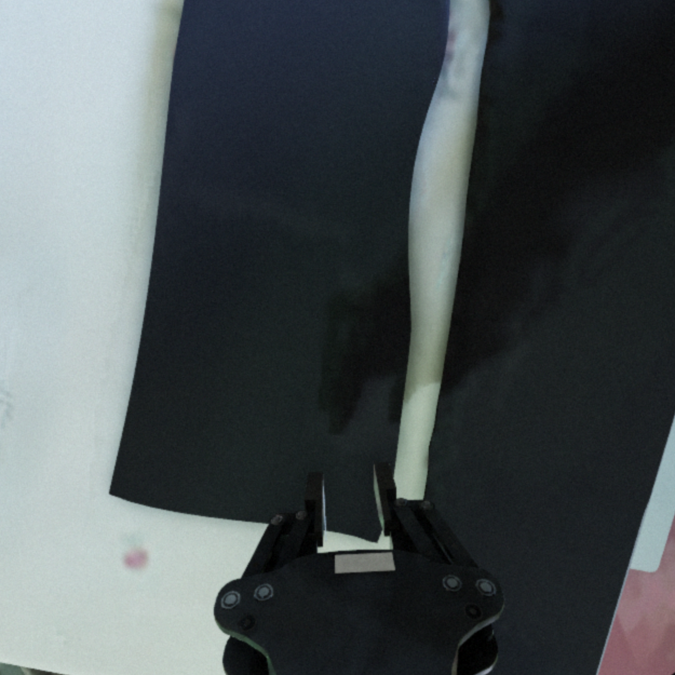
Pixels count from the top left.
Depth reading at the spot at column 453, row 423? 9.0 inches
How far does the camera sit from the spot at column 88, row 388? 9.0 inches
In terms of distance from the camera, by what margin does the spot at column 647, row 599 exceed the spot at column 31, row 401? 34.7 inches
